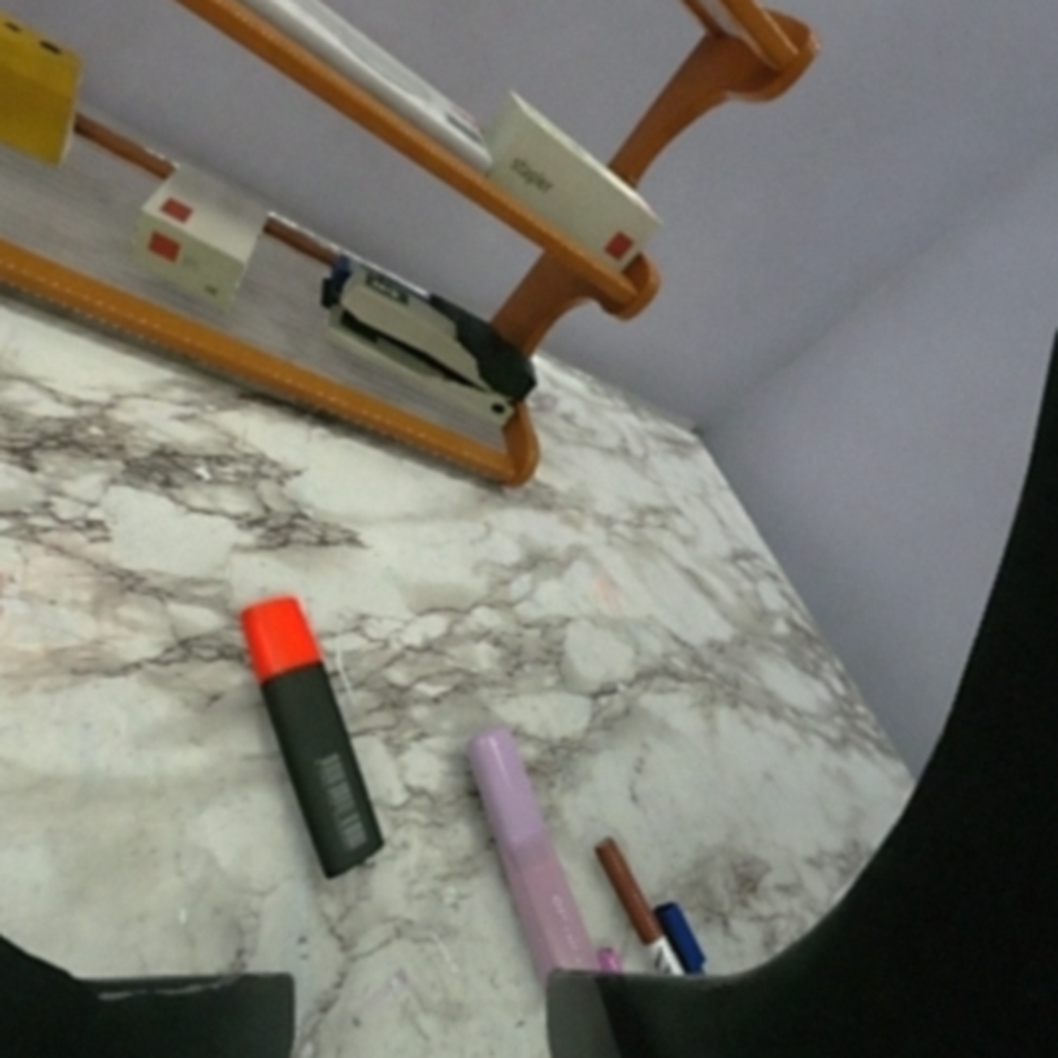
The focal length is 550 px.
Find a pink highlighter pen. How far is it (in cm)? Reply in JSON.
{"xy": [536, 911], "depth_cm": 21.9}
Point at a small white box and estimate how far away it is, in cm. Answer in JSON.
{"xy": [193, 235], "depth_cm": 30.4}
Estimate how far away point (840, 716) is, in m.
0.509
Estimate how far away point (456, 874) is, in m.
0.226
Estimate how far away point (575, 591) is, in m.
0.395
